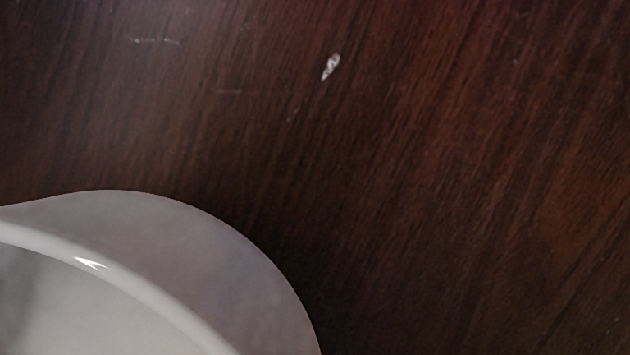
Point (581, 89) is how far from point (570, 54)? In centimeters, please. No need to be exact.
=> 1 cm.
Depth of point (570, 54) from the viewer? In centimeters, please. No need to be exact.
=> 14 cm.
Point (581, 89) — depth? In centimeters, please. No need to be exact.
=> 14 cm.
